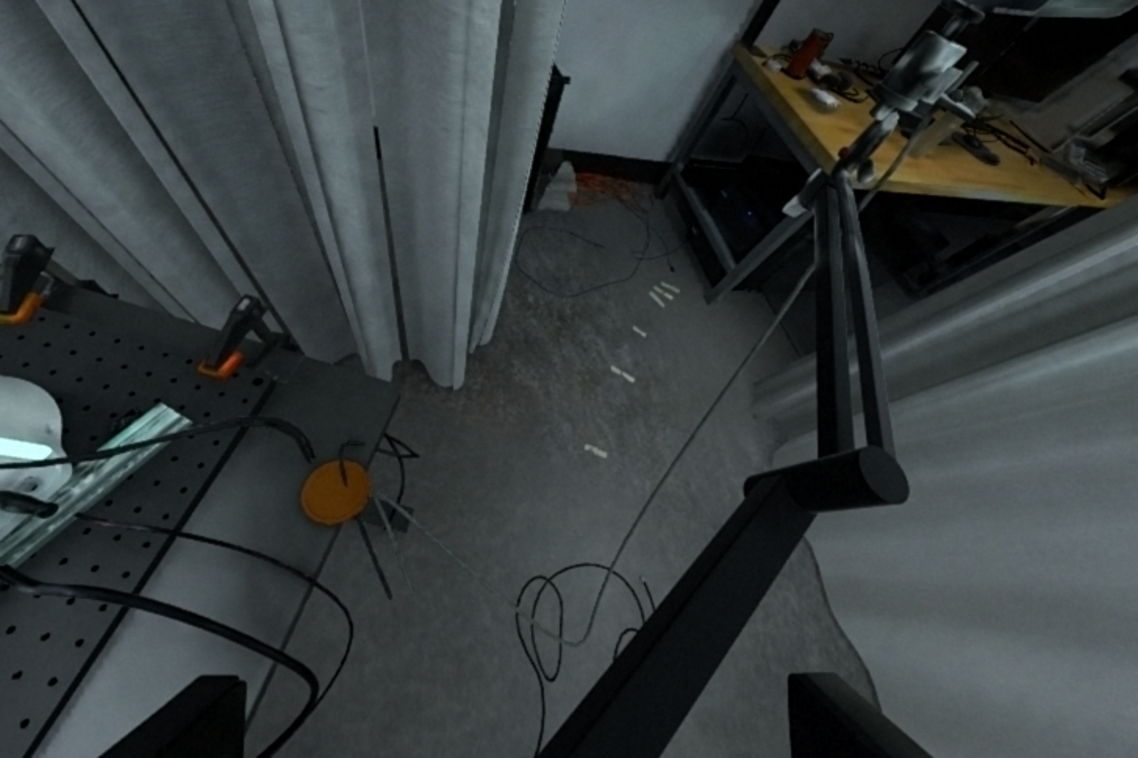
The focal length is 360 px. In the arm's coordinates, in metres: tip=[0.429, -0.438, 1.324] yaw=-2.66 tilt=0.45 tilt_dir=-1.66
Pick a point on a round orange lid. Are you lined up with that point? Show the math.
Round orange lid: pixel (339, 507)
Where the gripper would land: (438, 563)
Error right in the picture ~ -0.124 m
Error up in the picture ~ 0.068 m
Picture right, in the arm's axes = (cos(yaw), sin(yaw)) = (cos(-2.66), sin(-2.66)) = (-0.886, -0.463)
Picture up, in the arm's axes = (-sin(yaw), cos(yaw)) = (0.463, -0.886)
Move = error right * picture right + error up * picture up = -0.124 * (-0.886, -0.463) + 0.068 * (0.463, -0.886) = (0.141, -0.003) m
Goal = tip + move = (0.429, -0.438) + (0.141, -0.003) = (0.570, -0.441) m
Distance to move = sqrt(0.141**2 + (-0.003)**2) = 0.141 m
Lined up (within 0.02 m)? 0.141 >= 0.02, so no
